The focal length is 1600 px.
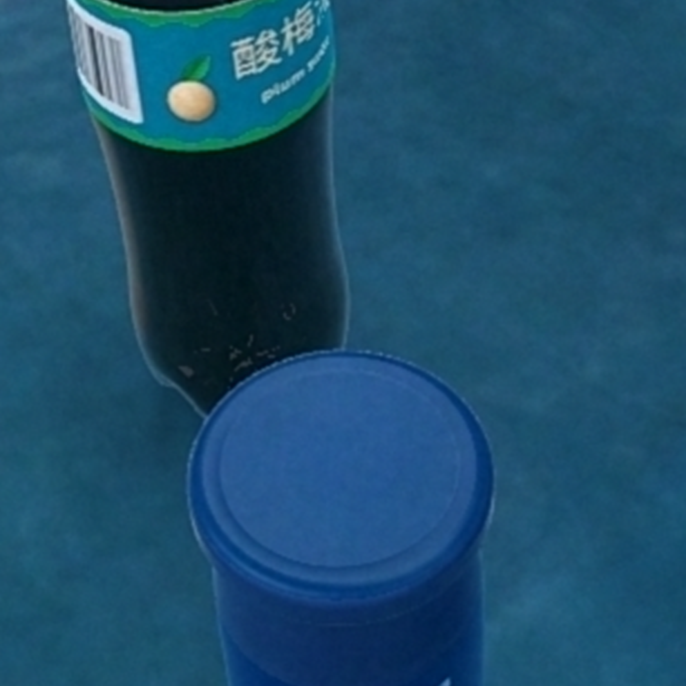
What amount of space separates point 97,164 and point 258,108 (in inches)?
7.53

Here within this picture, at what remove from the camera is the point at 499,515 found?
454 mm

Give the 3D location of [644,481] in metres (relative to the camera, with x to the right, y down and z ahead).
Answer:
(0.085, 0.039, 0.459)

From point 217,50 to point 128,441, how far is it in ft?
0.511

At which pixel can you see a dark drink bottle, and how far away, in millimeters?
(188,99), 368 millimeters

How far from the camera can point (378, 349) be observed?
494 millimetres

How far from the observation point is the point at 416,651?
0.259 m

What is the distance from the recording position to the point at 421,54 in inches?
22.97

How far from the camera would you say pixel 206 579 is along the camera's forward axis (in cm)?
44.4

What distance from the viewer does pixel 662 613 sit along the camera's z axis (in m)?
0.432

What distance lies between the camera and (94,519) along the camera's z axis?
45.9cm

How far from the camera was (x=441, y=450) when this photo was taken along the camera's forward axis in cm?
25.5

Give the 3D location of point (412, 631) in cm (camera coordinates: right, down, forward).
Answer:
(1.1, 4.5, 25.5)
